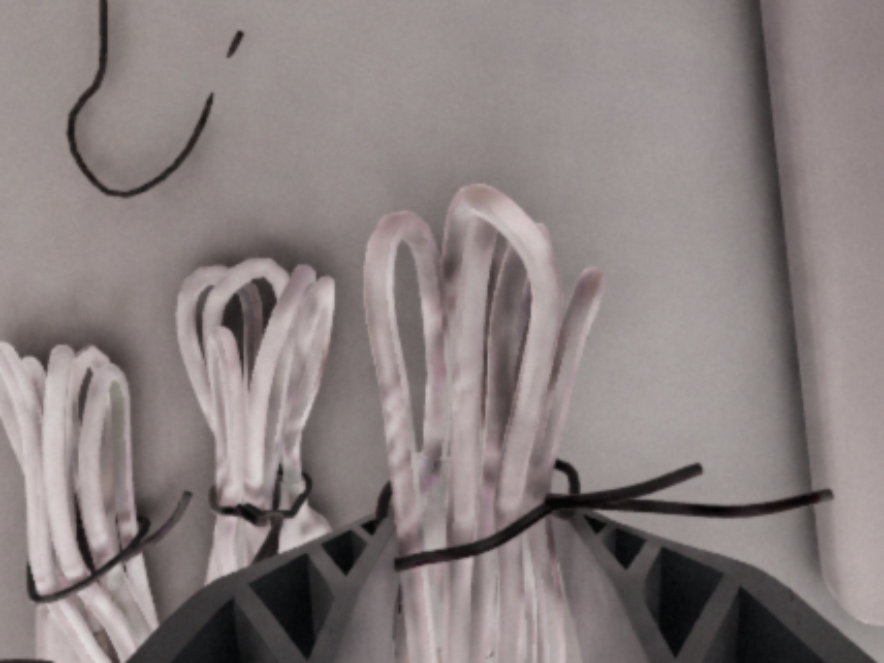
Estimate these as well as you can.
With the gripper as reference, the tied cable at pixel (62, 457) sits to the left.
